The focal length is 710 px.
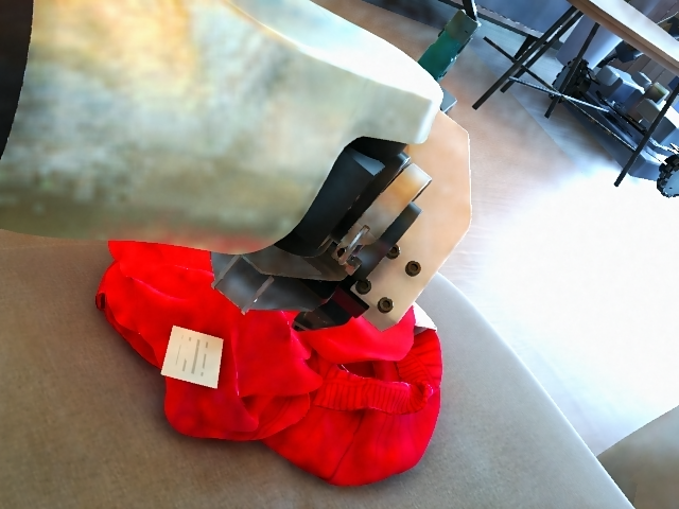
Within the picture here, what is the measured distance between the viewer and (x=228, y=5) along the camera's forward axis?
15.7 cm

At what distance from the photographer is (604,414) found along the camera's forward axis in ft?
4.498

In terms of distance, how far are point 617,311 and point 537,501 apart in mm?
1387

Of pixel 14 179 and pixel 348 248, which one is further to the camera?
pixel 348 248

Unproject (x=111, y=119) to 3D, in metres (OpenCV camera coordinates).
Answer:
(-0.046, -0.028, 0.146)

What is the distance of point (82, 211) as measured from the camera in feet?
0.512

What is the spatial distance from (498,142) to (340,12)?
63.4 cm

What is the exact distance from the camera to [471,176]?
1851 millimetres

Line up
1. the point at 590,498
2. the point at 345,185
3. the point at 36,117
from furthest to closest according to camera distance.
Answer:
1. the point at 590,498
2. the point at 345,185
3. the point at 36,117

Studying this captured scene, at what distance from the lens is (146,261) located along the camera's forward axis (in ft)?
1.356

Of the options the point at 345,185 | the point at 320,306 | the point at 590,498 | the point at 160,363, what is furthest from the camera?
the point at 590,498

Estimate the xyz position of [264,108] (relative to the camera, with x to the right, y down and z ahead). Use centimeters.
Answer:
(-1.7, -3.4, 16.6)

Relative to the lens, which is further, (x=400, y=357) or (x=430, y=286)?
(x=430, y=286)

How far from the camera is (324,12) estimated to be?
0.203 metres

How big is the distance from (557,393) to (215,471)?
3.552ft

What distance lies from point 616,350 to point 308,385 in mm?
1368

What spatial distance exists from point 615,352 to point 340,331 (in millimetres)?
1332

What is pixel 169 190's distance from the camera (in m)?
0.162

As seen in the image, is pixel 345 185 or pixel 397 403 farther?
pixel 397 403

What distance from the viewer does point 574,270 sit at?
178.1 cm

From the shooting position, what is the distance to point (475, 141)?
2.053 meters

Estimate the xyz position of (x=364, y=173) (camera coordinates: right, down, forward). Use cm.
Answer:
(0.7, -2.3, 20.1)

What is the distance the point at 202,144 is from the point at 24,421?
24.4 centimetres
